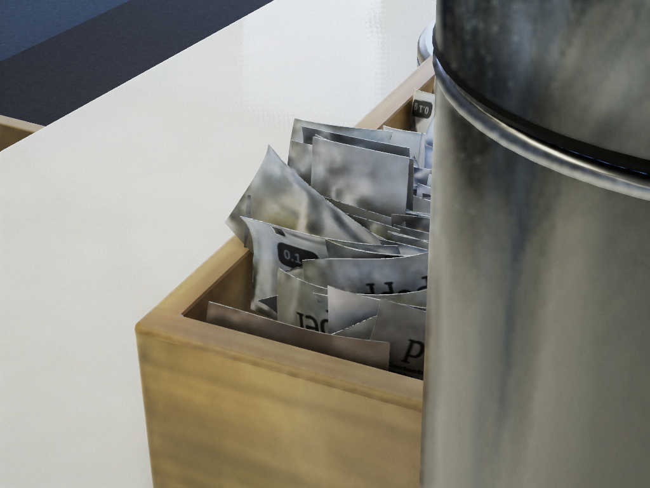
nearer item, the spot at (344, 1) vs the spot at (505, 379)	The spot at (505, 379).
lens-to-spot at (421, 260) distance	26 cm.
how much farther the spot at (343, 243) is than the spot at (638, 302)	17 cm.
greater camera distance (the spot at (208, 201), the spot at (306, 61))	The spot at (306, 61).
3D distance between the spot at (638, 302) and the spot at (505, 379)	2 cm.
